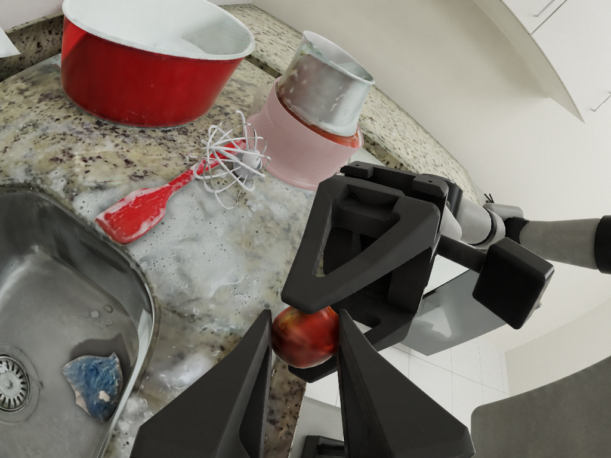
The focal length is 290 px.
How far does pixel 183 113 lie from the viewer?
369 millimetres

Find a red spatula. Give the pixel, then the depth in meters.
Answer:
(130, 223), 0.267 meters

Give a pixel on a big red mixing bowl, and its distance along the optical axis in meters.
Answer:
[114, 62], 0.247 meters

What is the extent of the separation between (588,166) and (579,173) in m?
0.074

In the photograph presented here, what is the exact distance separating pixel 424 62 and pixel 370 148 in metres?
0.658

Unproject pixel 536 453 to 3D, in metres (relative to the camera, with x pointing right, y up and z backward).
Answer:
(0.333, -0.324, -0.234)

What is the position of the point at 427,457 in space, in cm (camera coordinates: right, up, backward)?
(2.4, -4.4, -4.1)

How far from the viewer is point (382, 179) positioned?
0.167 metres

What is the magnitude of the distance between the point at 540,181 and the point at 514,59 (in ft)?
2.304

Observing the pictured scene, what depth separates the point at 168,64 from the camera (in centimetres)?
27.7

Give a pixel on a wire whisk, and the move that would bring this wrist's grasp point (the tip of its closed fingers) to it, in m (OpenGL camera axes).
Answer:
(249,160), offset (-0.078, 0.133, -0.272)

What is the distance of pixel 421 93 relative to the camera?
1136mm

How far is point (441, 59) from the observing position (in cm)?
100.7

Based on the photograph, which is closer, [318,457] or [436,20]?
[318,457]

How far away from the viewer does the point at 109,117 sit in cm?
31.1

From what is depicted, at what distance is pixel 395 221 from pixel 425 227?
1.5 cm

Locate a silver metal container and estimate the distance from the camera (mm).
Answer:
(318, 98), 402 mm

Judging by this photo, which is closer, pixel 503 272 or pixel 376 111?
pixel 503 272

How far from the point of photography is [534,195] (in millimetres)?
1297

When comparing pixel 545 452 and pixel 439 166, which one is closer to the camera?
pixel 545 452

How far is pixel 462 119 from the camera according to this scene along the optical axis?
1162mm
